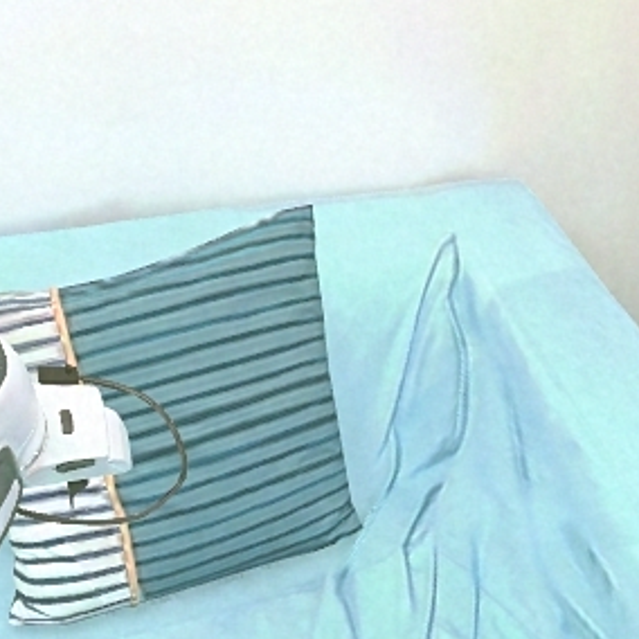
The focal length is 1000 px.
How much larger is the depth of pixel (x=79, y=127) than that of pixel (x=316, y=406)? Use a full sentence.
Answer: The front-to-back separation from pixel (x=316, y=406) back to pixel (x=79, y=127) is 0.20 metres.
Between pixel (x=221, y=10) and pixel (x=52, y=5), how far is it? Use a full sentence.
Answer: Pixel (x=221, y=10) lies at a distance from pixel (x=52, y=5) of about 0.22 metres.
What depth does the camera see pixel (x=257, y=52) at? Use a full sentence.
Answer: The z-distance from the camera to pixel (x=257, y=52) is 1.43 metres.
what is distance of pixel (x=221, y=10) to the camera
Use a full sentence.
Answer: The distance between the lens and pixel (x=221, y=10) is 1.38 metres.
